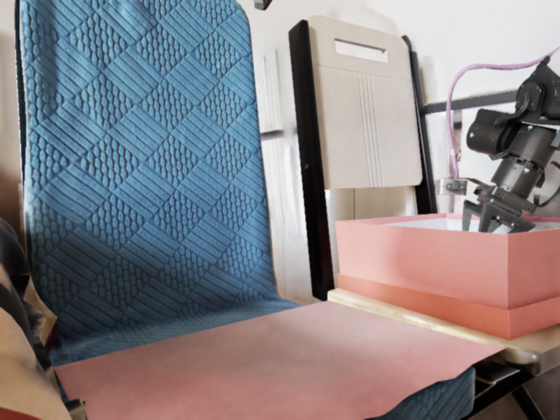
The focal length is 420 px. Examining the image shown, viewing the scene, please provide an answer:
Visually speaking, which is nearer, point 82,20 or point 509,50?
point 82,20

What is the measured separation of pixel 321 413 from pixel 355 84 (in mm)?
667

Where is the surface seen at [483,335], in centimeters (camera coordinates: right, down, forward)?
(24.1, 14.8, 50.2)

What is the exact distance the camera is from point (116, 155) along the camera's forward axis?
0.594 m

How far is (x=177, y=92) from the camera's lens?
25.60 inches

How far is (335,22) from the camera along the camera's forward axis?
2.703 feet

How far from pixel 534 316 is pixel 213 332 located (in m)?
0.390

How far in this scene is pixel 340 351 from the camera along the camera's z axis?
461 mm

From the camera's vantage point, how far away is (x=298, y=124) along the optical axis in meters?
0.782

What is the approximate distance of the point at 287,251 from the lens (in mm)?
1535

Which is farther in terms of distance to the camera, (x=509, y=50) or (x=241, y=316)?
(x=509, y=50)

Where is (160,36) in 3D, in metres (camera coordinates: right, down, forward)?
(-0.182, -0.263, 0.642)

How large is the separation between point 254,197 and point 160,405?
39.4 centimetres

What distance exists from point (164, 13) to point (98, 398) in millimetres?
542

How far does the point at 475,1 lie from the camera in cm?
91.3

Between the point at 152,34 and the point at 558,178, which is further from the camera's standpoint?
the point at 558,178

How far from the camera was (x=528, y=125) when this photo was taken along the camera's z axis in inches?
24.48

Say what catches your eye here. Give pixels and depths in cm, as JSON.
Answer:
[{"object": "pink shoe box lid", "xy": [501, 319], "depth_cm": 48.5}]
